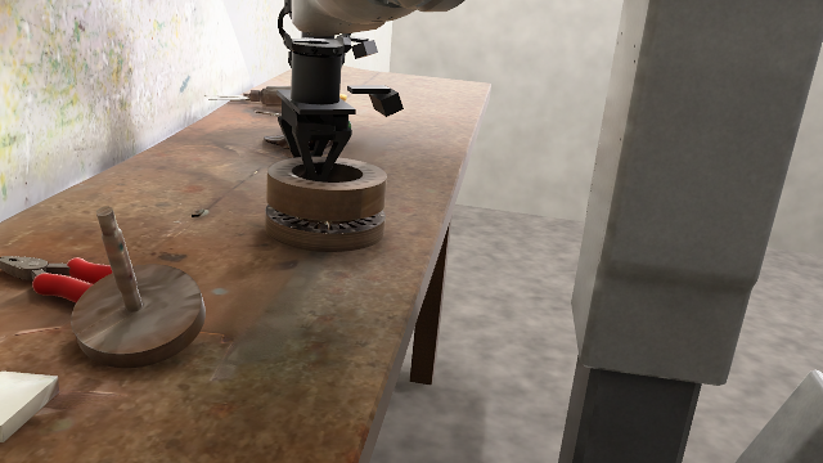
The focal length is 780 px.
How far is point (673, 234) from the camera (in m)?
0.767
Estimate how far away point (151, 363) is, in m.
0.605
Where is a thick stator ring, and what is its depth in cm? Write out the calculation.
Pixel: (358, 192)
Endpoints: (266, 187), (385, 191)
Size in pixels = √((385 − 266)² + (191 − 187)²) = 119 px
Real size ≈ 13.3 cm
Distance = focal length × real size / size in pixels = 780 × 13.3 / 119 = 87.2 cm
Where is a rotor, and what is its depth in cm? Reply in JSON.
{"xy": [106, 331], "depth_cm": 61.1}
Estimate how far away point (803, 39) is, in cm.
69.0
